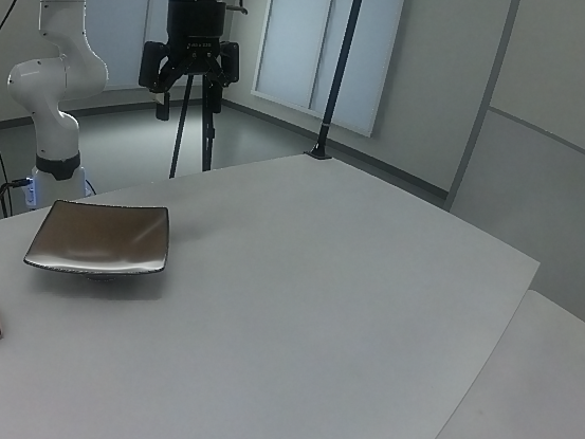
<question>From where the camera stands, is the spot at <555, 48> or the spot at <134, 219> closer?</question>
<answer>Looking at the spot at <555, 48> and the spot at <134, 219>, what sits nearer the lens is the spot at <134, 219>.</answer>
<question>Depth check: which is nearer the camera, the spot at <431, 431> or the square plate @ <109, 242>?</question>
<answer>For the spot at <431, 431> versus the square plate @ <109, 242>, closer to the camera is the spot at <431, 431>.</answer>
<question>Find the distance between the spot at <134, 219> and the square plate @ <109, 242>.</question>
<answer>As the crow flies, the spot at <134, 219> to the square plate @ <109, 242> is 65 mm.</answer>
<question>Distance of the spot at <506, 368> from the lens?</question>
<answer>The depth of the spot at <506, 368> is 668 mm.</answer>
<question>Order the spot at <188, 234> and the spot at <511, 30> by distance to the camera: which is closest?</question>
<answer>Weighing the spot at <188, 234> against the spot at <511, 30> for camera distance, the nearer is the spot at <188, 234>.</answer>
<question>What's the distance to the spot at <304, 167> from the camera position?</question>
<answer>In camera coordinates, the spot at <304, 167> has a depth of 1326 mm.</answer>
